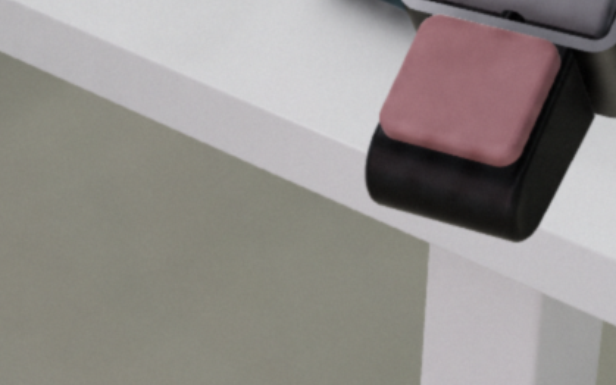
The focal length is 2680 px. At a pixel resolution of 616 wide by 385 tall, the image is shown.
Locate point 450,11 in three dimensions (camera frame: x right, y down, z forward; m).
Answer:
(0.021, -0.027, 0.395)

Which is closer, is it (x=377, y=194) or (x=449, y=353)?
(x=377, y=194)

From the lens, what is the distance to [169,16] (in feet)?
3.118

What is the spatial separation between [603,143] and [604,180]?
0.022 metres

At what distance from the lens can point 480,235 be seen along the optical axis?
867 mm

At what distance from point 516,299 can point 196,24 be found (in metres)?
0.151

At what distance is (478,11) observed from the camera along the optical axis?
399mm

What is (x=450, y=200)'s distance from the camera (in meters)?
0.385

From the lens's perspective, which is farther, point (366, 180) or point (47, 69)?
point (47, 69)

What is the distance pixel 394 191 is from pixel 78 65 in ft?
1.876

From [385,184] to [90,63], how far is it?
566 millimetres

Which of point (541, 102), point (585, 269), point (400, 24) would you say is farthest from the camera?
point (400, 24)

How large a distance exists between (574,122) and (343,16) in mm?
563

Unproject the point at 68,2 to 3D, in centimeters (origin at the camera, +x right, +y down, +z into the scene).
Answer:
(-8.6, -6.8, 95.7)

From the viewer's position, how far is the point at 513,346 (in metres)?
0.974

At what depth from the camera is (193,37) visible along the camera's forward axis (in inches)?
36.97

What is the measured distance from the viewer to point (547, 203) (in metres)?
0.392

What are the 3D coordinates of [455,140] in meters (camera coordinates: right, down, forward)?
(0.021, -0.007, 0.381)

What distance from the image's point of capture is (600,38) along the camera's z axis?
0.391 metres

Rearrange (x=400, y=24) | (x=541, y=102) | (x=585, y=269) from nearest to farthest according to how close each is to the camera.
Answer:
(x=541, y=102), (x=585, y=269), (x=400, y=24)

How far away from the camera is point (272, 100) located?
0.906m

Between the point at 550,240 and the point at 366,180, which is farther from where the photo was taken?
the point at 550,240

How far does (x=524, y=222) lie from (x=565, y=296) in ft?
1.555
